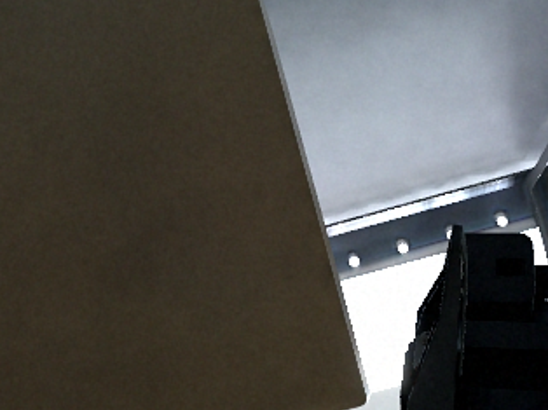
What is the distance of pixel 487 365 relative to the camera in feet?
1.495

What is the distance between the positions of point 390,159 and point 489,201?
191mm

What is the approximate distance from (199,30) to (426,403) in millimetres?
195

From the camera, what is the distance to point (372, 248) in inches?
38.29

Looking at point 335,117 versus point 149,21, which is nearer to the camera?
point 149,21

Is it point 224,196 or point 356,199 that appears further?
point 356,199

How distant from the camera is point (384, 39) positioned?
0.571 metres

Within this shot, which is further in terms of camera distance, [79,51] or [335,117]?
[335,117]

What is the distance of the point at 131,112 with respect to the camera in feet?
1.092

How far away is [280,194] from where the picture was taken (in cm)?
32.2

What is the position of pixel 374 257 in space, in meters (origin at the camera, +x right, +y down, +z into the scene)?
(0.101, 0.053, 0.970)

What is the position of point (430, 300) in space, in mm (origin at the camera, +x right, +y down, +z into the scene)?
(73, 45, 452)

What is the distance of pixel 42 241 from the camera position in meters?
0.328

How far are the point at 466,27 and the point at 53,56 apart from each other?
1.038 ft

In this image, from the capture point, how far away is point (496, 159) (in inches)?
35.98

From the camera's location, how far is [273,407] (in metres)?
0.309
